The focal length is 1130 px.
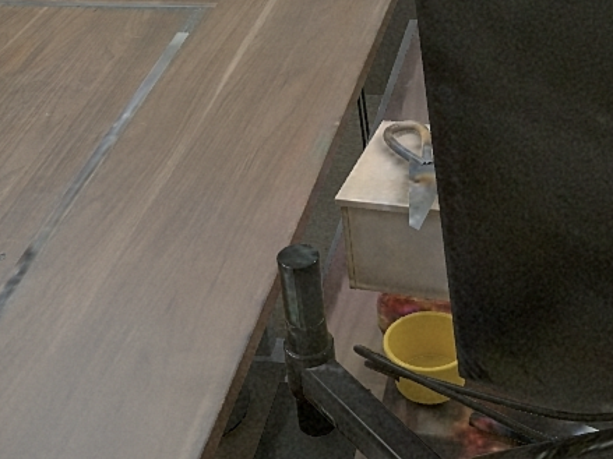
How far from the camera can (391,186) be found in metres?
1.070

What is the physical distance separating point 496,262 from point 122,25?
3.269ft

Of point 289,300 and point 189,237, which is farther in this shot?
point 189,237

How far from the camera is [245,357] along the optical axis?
103.6 centimetres

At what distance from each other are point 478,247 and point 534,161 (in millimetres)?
109

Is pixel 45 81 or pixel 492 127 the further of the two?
pixel 45 81

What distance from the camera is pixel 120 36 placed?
1610 mm

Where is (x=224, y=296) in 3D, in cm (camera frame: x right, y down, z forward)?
(-8.0, 6.5, 110.4)

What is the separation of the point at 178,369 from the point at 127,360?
5.0cm

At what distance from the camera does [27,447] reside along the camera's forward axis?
96.3 centimetres

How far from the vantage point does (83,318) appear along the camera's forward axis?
3.597 ft

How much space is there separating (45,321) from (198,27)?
64.6 cm

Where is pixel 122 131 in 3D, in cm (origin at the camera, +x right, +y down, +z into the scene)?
(-22.4, -11.9, 138.7)

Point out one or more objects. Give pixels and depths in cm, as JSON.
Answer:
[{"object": "scissors", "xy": [418, 209], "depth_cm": 101.9}]

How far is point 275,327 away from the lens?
2.414 metres

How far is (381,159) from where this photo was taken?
1112mm

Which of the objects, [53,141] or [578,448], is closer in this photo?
[578,448]

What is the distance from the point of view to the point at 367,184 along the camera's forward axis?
1077mm
